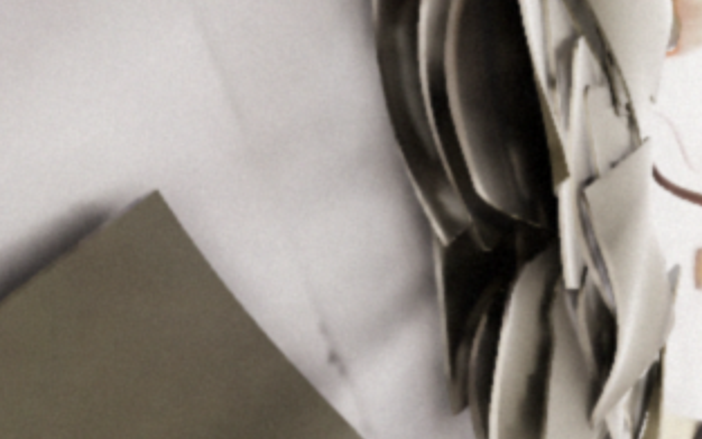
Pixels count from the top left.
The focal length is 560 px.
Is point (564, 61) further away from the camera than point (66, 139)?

Yes.

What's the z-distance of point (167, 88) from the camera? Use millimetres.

165

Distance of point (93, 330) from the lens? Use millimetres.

145

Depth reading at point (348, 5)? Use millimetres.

204

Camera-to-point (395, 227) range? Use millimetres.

226

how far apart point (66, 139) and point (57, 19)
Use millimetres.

26

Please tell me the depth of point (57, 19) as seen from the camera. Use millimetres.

148

